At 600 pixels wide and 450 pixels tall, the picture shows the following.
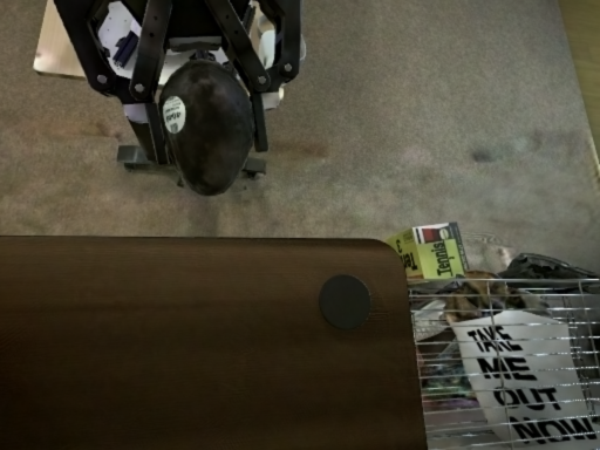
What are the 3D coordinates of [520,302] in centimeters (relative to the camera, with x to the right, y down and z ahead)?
(66.5, 23.5, 103.0)

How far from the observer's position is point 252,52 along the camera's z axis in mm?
213

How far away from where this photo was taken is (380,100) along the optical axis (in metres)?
1.947

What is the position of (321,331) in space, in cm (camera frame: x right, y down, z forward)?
(1.1, 5.3, 17.2)

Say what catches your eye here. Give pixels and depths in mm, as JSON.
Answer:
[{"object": "avocado", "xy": [206, 154], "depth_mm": 206}]

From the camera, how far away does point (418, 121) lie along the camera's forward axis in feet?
6.483

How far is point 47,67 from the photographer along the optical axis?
90.8cm

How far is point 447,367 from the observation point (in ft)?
3.989

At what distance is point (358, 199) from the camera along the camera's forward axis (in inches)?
69.42

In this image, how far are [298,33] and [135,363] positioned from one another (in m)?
0.208

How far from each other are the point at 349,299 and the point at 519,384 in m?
1.057

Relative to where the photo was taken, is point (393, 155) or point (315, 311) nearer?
point (315, 311)

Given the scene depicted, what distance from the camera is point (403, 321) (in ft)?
0.598

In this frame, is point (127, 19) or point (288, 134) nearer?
point (127, 19)

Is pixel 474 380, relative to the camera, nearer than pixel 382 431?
No

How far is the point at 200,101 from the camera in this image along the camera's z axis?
0.198m

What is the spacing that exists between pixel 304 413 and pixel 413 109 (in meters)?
2.083

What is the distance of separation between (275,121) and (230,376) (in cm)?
173.4
